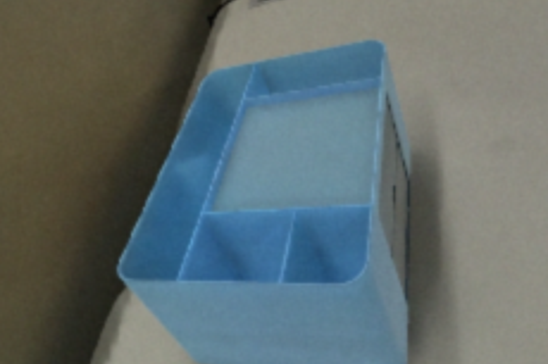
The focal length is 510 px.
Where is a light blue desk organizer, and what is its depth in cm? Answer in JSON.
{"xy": [303, 179], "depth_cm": 29.5}
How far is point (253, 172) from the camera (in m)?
0.317
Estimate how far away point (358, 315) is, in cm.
24.2
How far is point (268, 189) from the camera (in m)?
0.301
